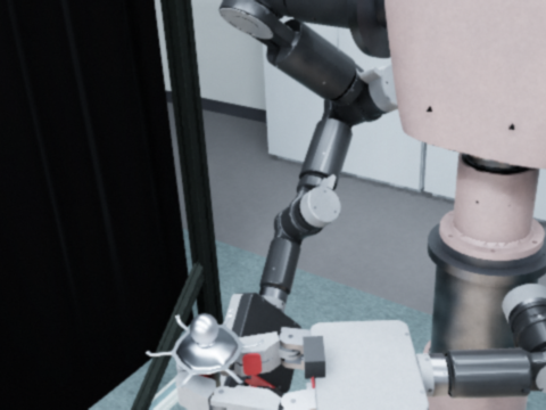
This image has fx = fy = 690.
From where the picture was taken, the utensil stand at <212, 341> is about seventy-three centimetres away.
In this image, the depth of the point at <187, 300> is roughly two hundred thirteen centimetres.
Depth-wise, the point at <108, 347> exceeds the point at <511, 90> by one hundred forty-four centimetres.
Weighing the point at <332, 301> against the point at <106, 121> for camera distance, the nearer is the point at <106, 121>.
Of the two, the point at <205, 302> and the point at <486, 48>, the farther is the point at <205, 302>.
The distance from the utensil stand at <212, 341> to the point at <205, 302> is one hundred fifty-one centimetres.
